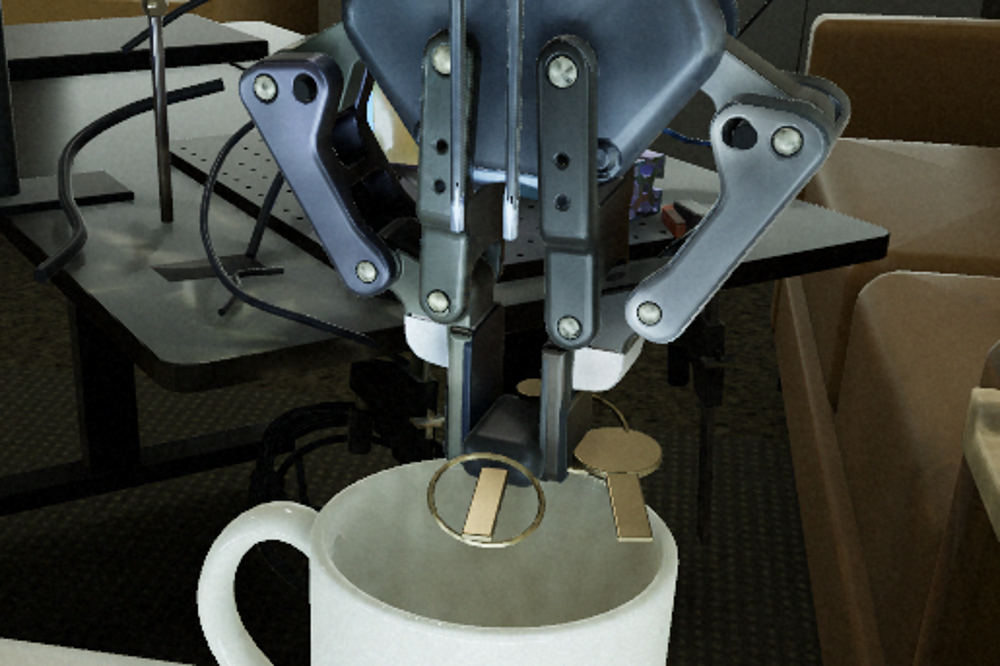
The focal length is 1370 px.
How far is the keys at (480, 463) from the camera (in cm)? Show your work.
Actual span ≈ 2.5 cm
Edges: (442, 465), (543, 462)
Span in pixels = √((543 - 442)² + (465 - 462)²) = 101 px
Depth = focal length × actual span / span in pixels = 1370 × 2.5 / 101 = 33.9 cm
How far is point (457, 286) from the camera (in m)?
0.316
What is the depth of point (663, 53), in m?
0.272
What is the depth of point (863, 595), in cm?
151.1
